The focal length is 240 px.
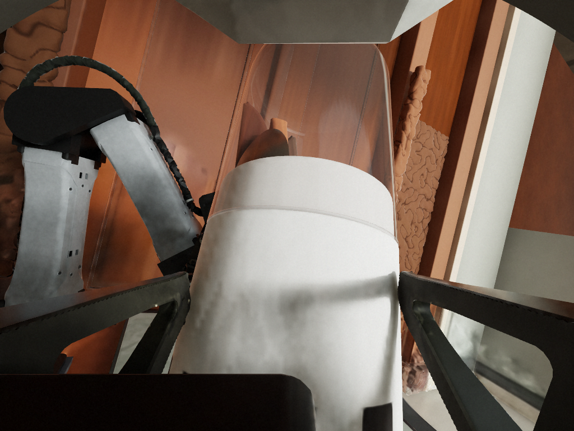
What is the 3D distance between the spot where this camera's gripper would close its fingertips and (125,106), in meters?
0.302

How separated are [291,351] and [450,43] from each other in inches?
60.75

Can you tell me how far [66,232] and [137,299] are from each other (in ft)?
1.082

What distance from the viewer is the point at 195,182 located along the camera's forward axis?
0.701 metres

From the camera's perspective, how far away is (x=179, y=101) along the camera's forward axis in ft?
2.176

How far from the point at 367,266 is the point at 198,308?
0.228ft

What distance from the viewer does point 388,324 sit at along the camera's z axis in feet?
0.311

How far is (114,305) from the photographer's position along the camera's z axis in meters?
0.061

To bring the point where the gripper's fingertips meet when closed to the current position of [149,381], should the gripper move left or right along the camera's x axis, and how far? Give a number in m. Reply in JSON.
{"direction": "left", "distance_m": 0.018}

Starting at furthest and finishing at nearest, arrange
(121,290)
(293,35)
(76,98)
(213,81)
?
(213,81), (76,98), (121,290), (293,35)

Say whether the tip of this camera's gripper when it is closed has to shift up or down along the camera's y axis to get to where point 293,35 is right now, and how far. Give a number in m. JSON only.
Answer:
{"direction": "up", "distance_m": 0.050}

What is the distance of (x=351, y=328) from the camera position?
0.084 m

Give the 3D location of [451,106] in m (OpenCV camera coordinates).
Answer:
(0.805, -0.531, 1.175)

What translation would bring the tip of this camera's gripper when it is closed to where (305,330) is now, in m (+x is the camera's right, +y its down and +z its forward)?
(0.003, 0.008, -0.026)

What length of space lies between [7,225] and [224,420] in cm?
68.7

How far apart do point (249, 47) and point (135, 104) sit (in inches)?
14.65

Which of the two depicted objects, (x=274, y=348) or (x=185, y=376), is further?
(x=274, y=348)

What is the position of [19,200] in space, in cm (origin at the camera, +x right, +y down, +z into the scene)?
(-52.1, -3.0, 46.7)

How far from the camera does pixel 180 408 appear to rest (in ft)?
0.077

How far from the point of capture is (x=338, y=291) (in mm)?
86

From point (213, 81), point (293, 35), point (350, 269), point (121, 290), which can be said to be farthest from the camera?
point (213, 81)

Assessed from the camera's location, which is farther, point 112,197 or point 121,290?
point 112,197

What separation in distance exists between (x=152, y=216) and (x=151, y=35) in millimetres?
589

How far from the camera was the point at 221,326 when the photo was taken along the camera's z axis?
3.39 inches

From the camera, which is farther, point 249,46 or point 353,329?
point 249,46

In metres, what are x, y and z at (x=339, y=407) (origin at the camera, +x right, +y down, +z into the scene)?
(0.016, 0.060, 0.075)

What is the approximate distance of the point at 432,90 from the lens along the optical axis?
1.100 m
